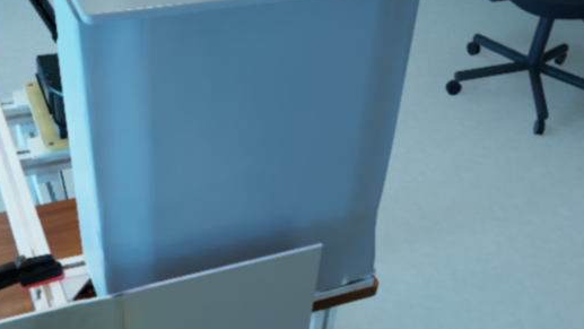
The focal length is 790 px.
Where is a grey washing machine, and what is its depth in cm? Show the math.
Position in the image: (281, 70)
Edge pixels: (67, 135), (399, 105)
Size in pixels = sqrt((399 - 67)^2 + (135 - 105)^2) = 333 px
Real size: about 39.7 cm
Depth = focal length * real size / size in pixels = 790 * 39.7 / 333 = 94.2 cm
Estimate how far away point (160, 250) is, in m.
0.947
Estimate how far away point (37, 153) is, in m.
1.289
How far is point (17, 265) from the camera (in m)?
1.051
